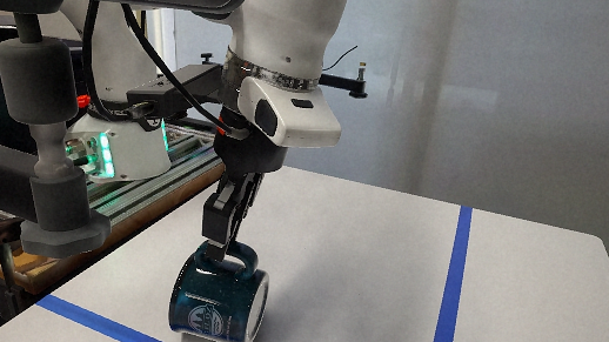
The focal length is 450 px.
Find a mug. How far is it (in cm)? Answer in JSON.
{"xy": [200, 308], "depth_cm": 51.2}
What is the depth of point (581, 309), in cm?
67.4
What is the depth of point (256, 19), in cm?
36.9
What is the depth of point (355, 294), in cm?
66.8
